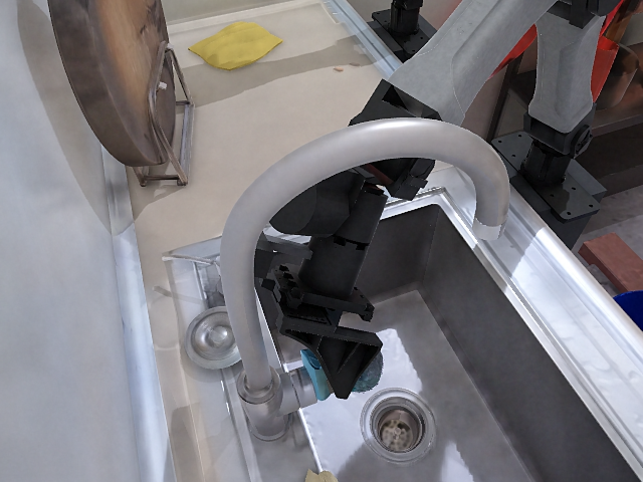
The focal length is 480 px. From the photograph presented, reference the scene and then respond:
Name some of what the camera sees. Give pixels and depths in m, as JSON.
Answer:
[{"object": "sink drain strainer", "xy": [398, 424], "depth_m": 0.803}, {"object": "yellow cleaning cloth", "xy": [234, 50], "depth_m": 1.014}, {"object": "faucet spout", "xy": [237, 293], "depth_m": 0.331}, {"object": "round brown chopping board", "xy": [134, 105], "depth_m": 0.645}, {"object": "steel faucet handle", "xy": [304, 385], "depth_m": 0.495}]

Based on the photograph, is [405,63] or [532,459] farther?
[532,459]

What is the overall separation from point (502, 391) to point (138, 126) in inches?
25.38

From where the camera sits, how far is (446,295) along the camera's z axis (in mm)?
814

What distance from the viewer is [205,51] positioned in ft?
3.362

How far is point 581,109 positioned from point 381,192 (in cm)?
35.4

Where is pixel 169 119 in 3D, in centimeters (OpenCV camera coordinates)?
(-25.8, -20.5, 82.1)

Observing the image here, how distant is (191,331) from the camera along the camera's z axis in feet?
1.970

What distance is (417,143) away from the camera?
269mm

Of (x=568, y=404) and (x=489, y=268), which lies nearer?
(x=568, y=404)

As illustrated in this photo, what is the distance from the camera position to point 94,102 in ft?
1.863

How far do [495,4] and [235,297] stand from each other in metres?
0.317

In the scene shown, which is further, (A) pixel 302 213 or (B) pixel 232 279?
(A) pixel 302 213

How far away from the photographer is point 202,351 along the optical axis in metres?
0.580

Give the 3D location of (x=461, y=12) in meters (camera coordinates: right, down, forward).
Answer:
(0.120, -0.195, 0.414)

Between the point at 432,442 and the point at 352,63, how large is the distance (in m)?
0.731

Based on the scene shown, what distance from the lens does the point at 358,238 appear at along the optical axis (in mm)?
448

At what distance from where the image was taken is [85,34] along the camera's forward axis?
1.727 ft
